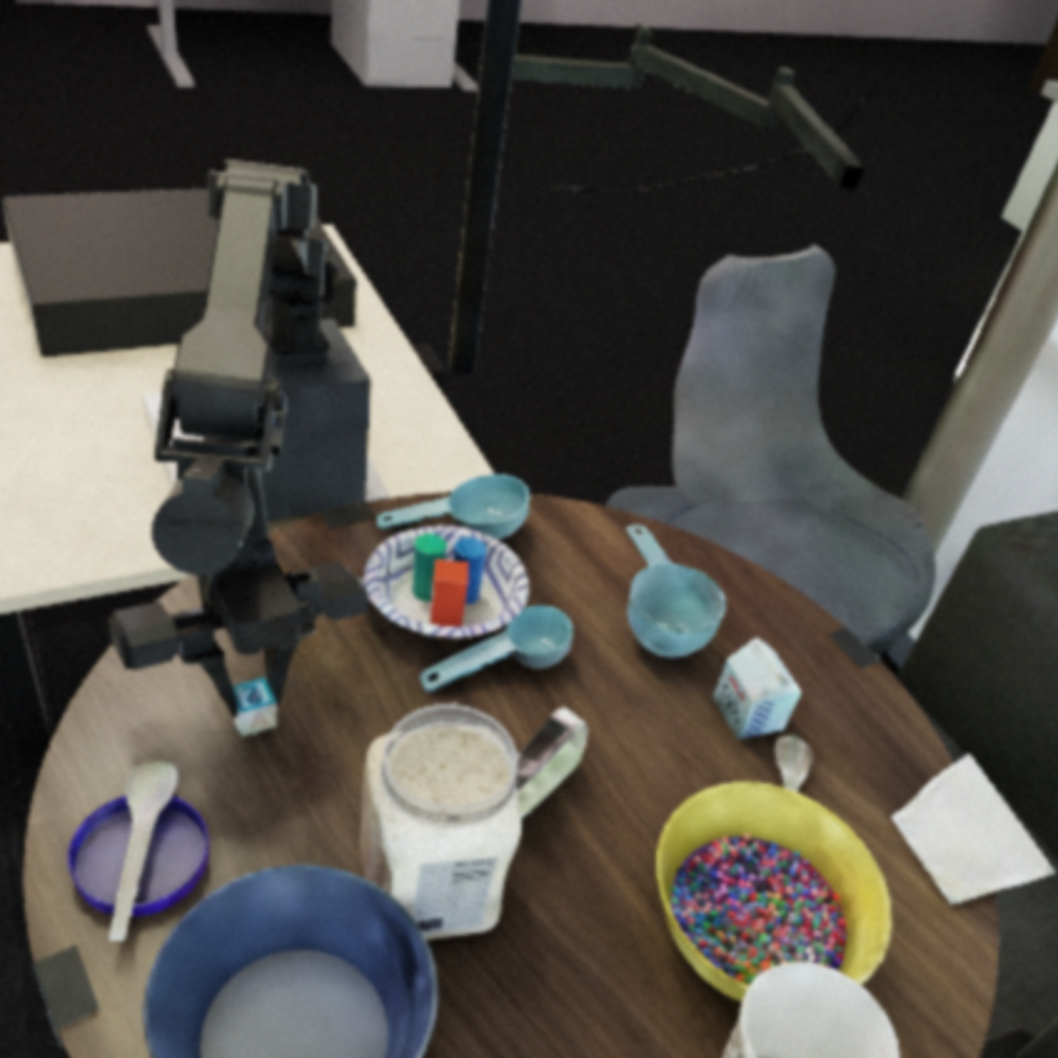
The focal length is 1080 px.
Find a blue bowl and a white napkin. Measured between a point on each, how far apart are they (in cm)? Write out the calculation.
Blue bowl: pixel (250, 974), depth ≈ 72.9 cm
White napkin: pixel (959, 847), depth ≈ 90.9 cm
Offset across the image ≈ 54.5 cm
Depth offset = 90.9 − 72.9 = 18.0 cm
Total distance = √(offset across the image² + depth offset²) = √(54.5² + 18.0²) = 57.4 cm
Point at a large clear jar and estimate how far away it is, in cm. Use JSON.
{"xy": [440, 862], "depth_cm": 69.8}
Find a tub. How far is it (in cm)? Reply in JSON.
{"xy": [812, 1029], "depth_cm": 71.0}
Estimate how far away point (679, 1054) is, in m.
0.743
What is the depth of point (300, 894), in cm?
73.0
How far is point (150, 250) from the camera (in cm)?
169.3
